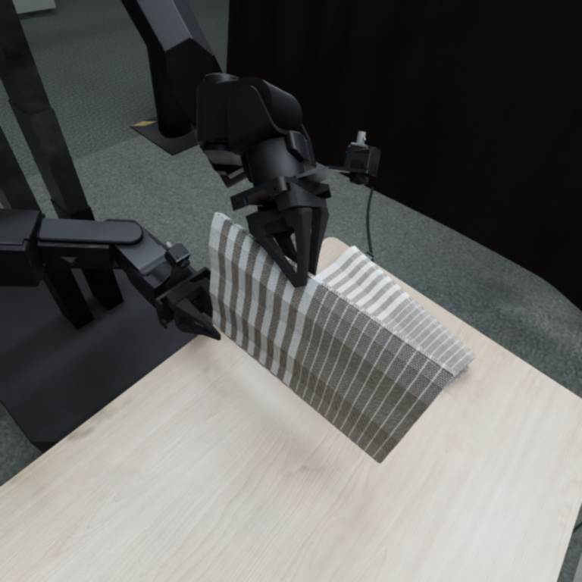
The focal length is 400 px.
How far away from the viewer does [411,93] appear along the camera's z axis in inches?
67.67

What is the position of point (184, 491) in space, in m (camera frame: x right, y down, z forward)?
(-0.141, 0.266, 0.525)

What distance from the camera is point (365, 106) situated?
6.179 feet

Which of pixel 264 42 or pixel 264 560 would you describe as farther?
pixel 264 42

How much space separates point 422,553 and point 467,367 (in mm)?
297

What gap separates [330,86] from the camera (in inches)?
75.15

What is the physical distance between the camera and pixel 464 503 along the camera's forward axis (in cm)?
55.4

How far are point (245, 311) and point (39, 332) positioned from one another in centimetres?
84.7

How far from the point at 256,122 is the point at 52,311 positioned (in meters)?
1.005

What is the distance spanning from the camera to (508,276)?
1.778m

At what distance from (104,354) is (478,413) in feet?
2.952

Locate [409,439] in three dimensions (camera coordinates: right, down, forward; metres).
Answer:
(0.181, 0.227, 0.603)

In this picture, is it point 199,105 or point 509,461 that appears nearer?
point 199,105

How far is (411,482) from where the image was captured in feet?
1.850

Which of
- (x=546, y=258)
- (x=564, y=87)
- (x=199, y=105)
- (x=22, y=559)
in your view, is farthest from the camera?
(x=546, y=258)

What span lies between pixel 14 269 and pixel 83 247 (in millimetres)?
100

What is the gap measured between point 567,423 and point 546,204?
1285 millimetres

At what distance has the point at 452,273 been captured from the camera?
1.748 meters

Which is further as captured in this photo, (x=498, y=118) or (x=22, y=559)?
(x=498, y=118)

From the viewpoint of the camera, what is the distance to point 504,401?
0.663 metres

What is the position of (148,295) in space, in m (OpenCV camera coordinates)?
(-0.230, 0.008, 0.637)

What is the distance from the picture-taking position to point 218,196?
1.907 metres

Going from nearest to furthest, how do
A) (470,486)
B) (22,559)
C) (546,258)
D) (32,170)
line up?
(22,559)
(470,486)
(546,258)
(32,170)
